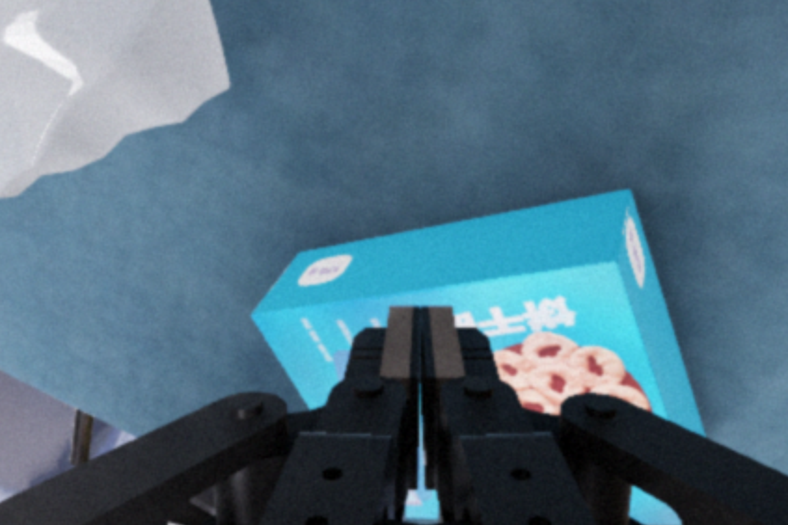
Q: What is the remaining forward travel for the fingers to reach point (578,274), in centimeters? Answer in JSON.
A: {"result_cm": 8.4}
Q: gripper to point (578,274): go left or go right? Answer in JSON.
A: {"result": "right"}
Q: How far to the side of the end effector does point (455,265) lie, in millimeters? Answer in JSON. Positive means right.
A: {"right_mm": 14}
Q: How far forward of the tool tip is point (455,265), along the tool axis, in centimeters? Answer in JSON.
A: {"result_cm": 11.6}
